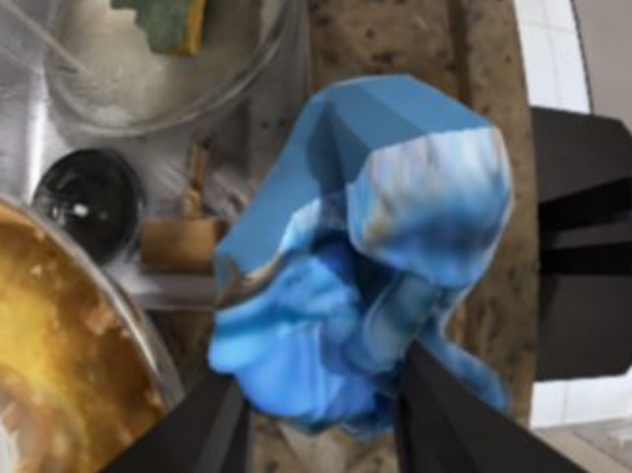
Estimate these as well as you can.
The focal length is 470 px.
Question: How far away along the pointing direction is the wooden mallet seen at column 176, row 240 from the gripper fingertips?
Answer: approx. 26.2 cm

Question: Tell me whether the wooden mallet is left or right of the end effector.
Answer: left

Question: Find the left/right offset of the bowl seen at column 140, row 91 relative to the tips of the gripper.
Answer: left by 14.7 cm

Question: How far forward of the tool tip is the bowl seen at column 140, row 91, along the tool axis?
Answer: approx. 33.7 cm

